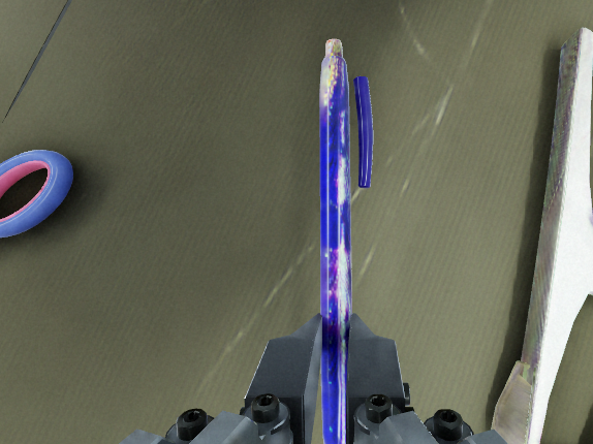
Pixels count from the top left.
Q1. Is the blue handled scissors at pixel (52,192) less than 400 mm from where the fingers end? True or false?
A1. true

